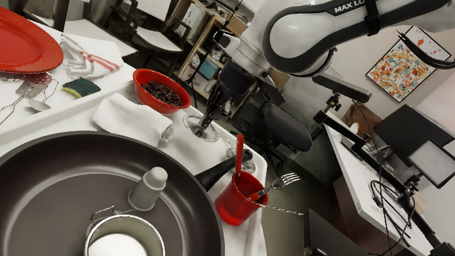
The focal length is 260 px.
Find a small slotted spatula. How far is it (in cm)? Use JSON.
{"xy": [35, 94], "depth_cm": 47.2}
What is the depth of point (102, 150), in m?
0.433
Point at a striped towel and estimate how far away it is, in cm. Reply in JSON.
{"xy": [86, 57], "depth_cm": 59.2}
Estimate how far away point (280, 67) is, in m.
0.406
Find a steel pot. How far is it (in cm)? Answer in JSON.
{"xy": [118, 251], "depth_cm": 34.7}
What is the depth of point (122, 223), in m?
0.358
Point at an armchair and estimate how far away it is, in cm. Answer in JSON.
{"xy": [143, 34], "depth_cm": 204.9}
